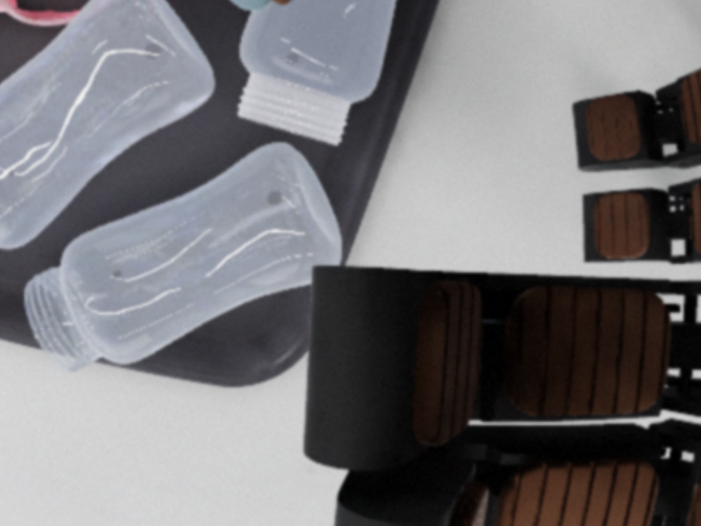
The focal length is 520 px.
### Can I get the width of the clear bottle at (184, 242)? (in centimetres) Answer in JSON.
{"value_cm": 5.7}

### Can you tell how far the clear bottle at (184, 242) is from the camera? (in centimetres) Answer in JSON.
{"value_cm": 21.4}

